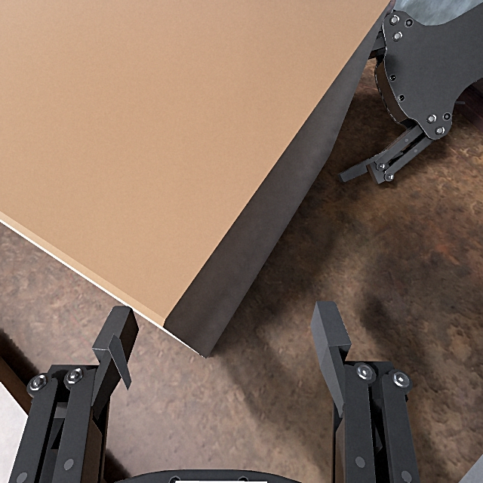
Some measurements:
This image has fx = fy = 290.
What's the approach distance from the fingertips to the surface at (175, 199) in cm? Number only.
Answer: 0.8
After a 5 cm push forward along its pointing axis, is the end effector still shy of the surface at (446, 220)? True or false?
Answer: True.
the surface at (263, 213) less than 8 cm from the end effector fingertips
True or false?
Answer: True.
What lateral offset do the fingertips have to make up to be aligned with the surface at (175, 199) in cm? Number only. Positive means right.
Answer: -1.4
